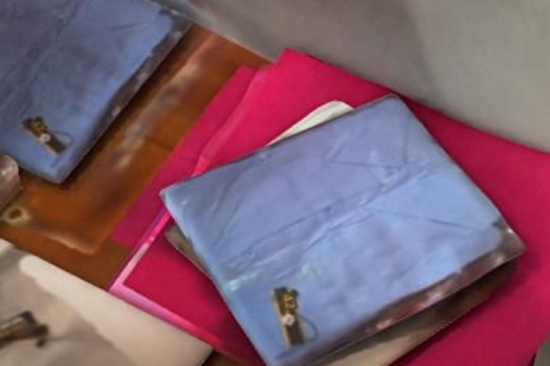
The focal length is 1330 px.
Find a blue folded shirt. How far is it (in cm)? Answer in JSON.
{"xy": [294, 208], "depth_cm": 135.7}
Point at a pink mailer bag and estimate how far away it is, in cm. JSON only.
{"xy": [155, 311], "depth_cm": 131.8}
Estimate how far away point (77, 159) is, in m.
1.421
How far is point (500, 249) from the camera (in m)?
1.326
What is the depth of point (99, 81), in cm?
148.7
